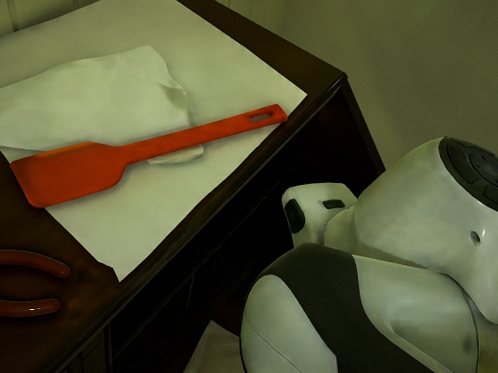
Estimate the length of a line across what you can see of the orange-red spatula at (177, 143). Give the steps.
True size ~ 25.5 cm
Edges: (20, 186), (286, 114)
Apparent size = sqrt((286 - 20)**2 + (186 - 114)**2) = 276 px
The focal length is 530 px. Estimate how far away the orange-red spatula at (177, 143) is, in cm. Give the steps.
Distance = focal length * true size / apparent size = 530 * 25.5 / 276 = 49.0 cm
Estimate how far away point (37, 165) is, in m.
0.436
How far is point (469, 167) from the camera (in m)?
0.318
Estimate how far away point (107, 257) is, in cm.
40.3
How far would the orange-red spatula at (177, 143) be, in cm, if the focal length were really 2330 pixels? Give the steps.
Distance = focal length * true size / apparent size = 2330 * 25.5 / 276 = 215.3 cm
